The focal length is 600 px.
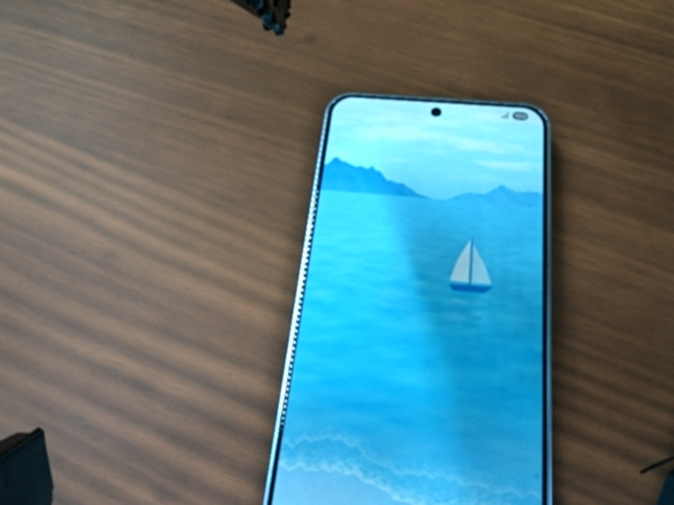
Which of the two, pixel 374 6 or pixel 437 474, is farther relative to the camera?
pixel 374 6

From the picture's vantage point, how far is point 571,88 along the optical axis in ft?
0.66

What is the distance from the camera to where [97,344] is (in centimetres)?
17.5

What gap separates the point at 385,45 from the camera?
0.690 ft

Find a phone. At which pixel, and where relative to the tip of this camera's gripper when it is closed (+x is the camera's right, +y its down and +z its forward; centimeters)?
[439,352], offset (2.5, -1.1, 6.4)

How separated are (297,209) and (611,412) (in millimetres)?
107

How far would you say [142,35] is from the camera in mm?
217

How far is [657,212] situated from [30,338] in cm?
19.3

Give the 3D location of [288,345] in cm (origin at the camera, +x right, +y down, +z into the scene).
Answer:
(-1.4, 2.7, 17.2)

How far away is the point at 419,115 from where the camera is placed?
18.9 cm

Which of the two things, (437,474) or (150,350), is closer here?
(437,474)

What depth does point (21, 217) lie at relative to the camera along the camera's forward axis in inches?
7.52

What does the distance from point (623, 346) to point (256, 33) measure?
0.16m

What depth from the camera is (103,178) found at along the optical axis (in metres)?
0.20

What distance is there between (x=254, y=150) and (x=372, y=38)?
0.197 ft

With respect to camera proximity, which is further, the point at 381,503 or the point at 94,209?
the point at 94,209

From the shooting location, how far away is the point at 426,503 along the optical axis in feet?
0.48

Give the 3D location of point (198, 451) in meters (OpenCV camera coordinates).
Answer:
(-0.038, 0.054, 0.162)
